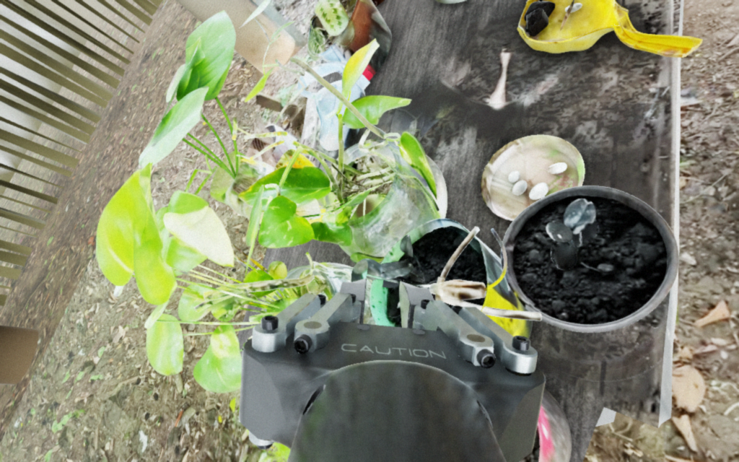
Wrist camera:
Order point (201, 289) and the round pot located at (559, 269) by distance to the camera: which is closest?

The round pot located at (559, 269)

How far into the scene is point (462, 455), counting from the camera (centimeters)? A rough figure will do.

About 6 cm

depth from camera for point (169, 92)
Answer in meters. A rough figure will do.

About 0.59 m

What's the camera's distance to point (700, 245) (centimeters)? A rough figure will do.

About 91 cm

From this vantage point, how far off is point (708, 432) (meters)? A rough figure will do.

About 0.80 m

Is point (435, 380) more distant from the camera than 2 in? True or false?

True

